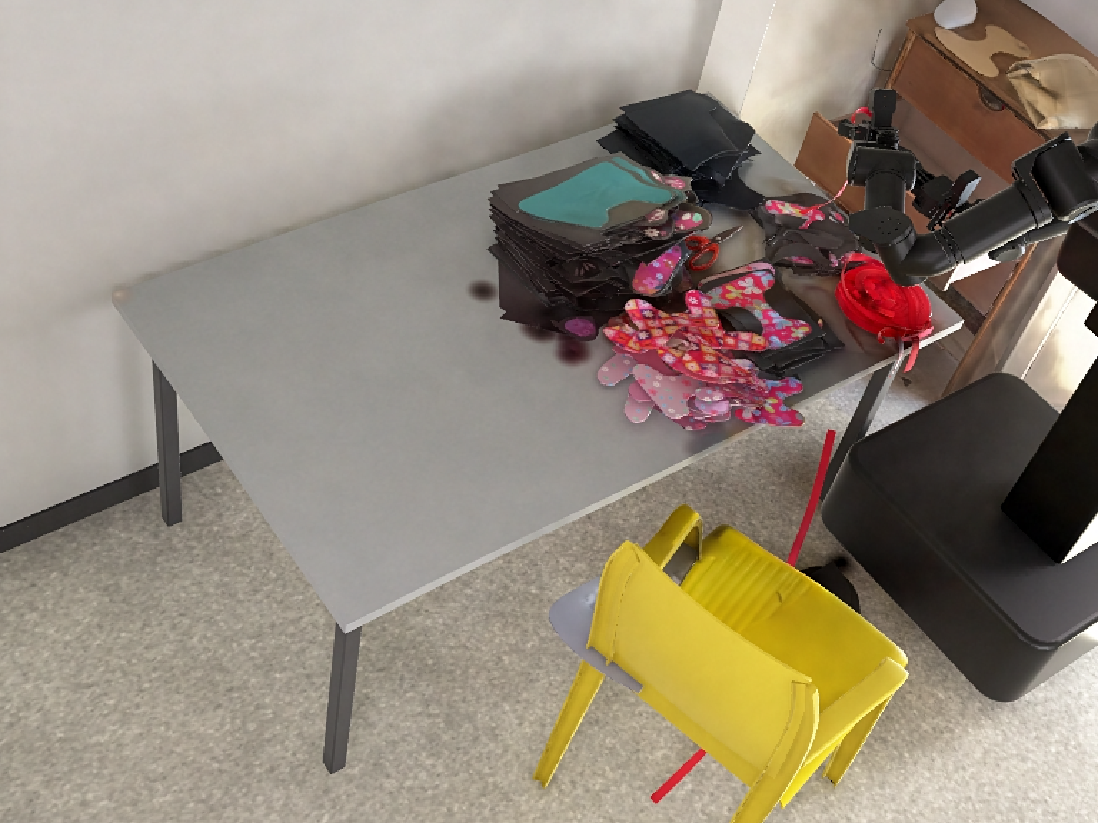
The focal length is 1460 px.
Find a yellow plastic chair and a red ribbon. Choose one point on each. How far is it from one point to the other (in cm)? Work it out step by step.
Yellow plastic chair: at (775, 716), depth ≈ 234.0 cm
Red ribbon: at (857, 290), depth ≈ 302.8 cm
Difference in the image plane ≈ 79.0 cm
Depth difference = 302.8 - 234.0 = 68.8 cm
Total distance = √(difference in the image plane² + depth difference²) = √(79.0² + 68.8²) = 104.8 cm
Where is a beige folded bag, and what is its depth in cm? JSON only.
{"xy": [1057, 89], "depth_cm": 330.5}
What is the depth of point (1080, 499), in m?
3.00
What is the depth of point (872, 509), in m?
3.21
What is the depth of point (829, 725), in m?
2.48
